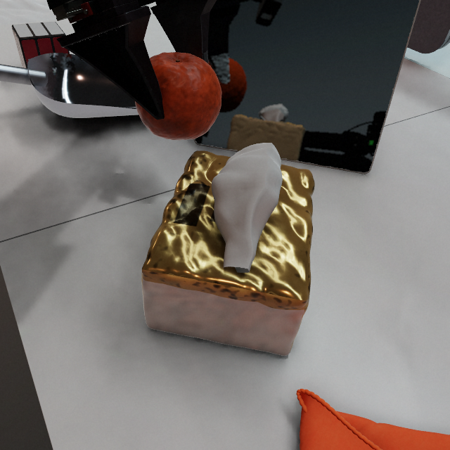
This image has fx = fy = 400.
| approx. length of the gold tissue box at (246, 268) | 13.7 cm |
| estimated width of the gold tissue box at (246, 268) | 9.5 cm |
